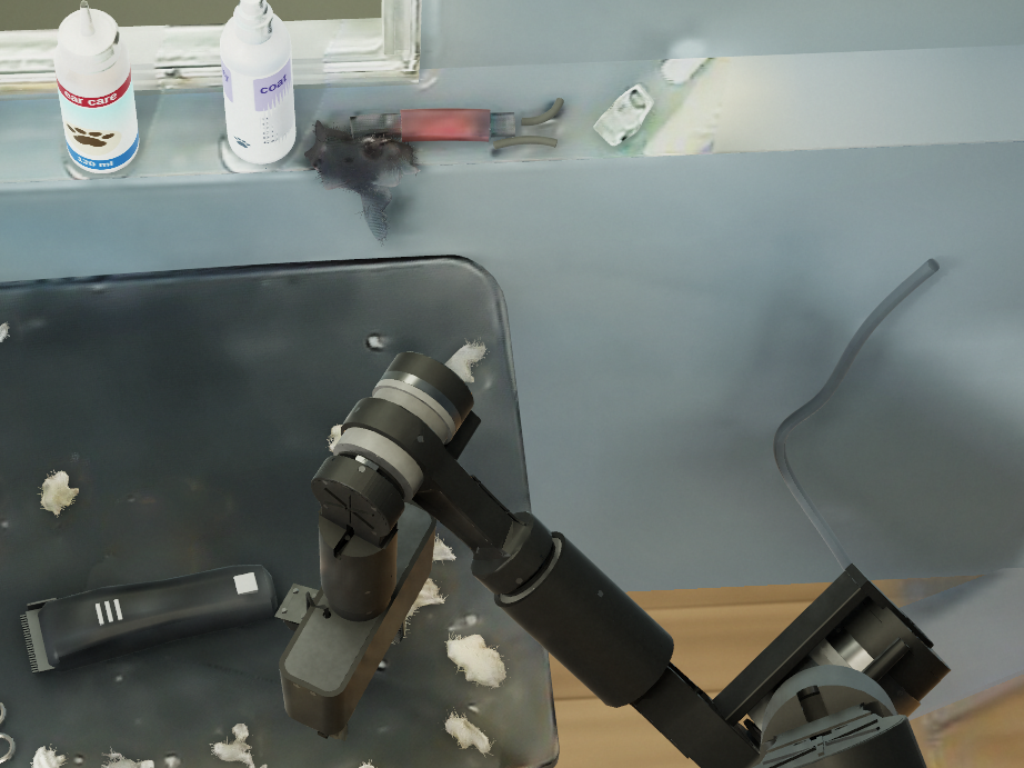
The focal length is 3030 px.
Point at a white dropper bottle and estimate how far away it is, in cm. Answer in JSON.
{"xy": [104, 137], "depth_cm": 210.5}
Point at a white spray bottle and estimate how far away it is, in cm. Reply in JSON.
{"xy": [248, 83], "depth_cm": 206.0}
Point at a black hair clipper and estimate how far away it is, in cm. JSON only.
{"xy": [161, 618], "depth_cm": 211.0}
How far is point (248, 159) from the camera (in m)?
2.151
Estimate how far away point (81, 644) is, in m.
2.105
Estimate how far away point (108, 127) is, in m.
2.095
